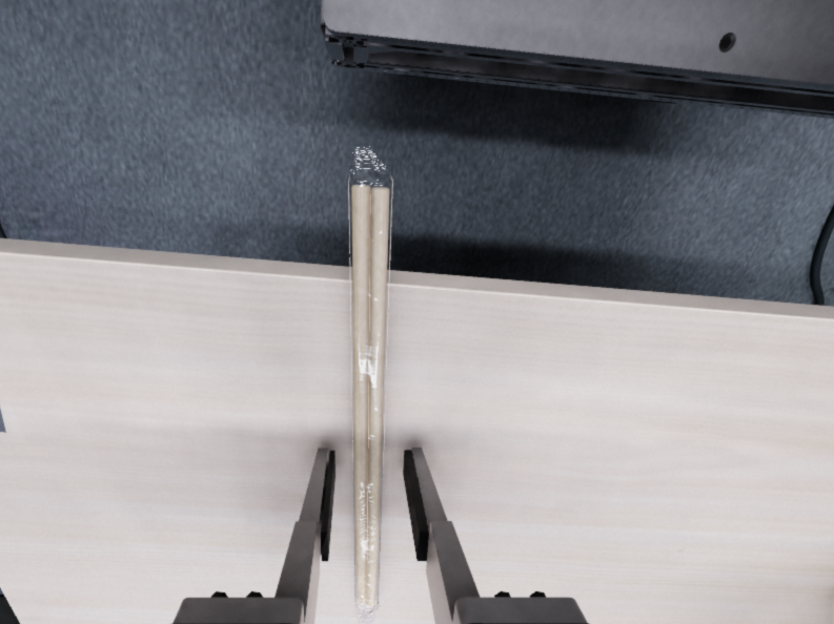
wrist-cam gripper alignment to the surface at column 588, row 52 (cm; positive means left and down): [-14, -19]
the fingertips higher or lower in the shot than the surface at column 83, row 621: higher
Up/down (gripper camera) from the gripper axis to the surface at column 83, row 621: down
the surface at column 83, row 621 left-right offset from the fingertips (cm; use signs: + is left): +16
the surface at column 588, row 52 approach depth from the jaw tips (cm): 17
